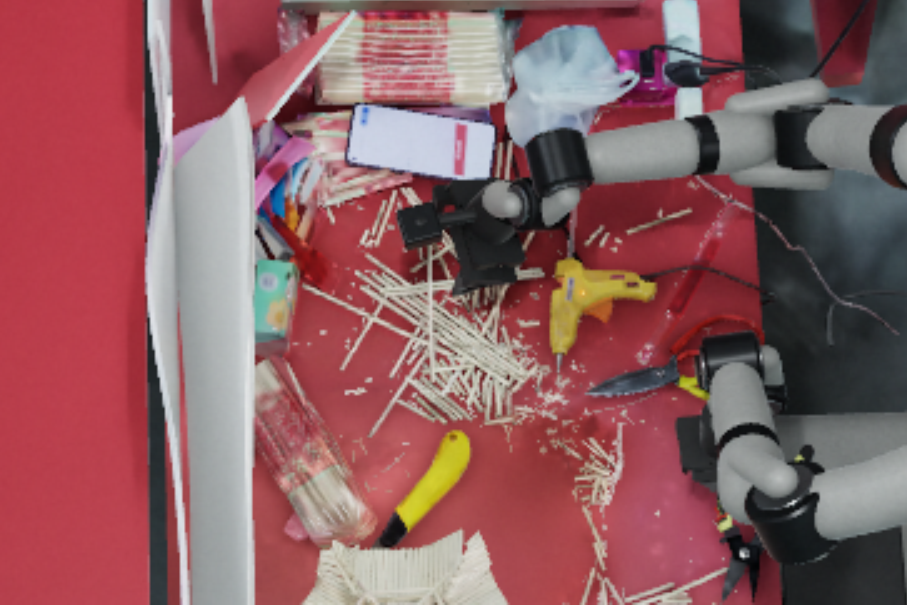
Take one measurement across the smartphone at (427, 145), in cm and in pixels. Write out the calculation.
True span ≈ 16.7 cm
Edges: (347, 133), (494, 156)
Span in the image = sqrt((494 - 347)^2 + (156 - 133)^2) = 149 px
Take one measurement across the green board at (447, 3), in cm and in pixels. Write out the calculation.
True span ≈ 40.2 cm
Edges: (282, 5), (641, 1)
Span in the image = sqrt((641 - 282)^2 + (5 - 1)^2) = 359 px
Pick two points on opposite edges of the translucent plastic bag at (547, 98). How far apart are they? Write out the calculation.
True span ≈ 14.7 cm
Edges: (510, 132), (604, 47)
Span in the image = sqrt((604 - 510)^2 + (132 - 47)^2) = 127 px
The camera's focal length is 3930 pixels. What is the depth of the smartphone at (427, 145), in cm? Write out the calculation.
Distance = focal length * true span / span in the image = 3930 * 16.7 / 149 = 440.5 cm
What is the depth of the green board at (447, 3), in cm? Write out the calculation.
Distance = focal length * true span / span in the image = 3930 * 40.2 / 359 = 440.1 cm
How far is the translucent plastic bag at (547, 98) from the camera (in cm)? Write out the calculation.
Distance = focal length * true span / span in the image = 3930 * 14.7 / 127 = 454.9 cm
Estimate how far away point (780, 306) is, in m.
5.150
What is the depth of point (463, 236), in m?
4.214
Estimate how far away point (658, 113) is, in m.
4.464
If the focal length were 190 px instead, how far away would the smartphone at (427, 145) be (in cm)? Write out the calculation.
Distance = focal length * true span / span in the image = 190 * 16.7 / 149 = 21.3 cm
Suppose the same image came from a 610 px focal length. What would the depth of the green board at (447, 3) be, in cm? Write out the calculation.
Distance = focal length * true span / span in the image = 610 * 40.2 / 359 = 68.3 cm
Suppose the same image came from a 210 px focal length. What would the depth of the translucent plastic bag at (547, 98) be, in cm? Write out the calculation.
Distance = focal length * true span / span in the image = 210 * 14.7 / 127 = 24.3 cm
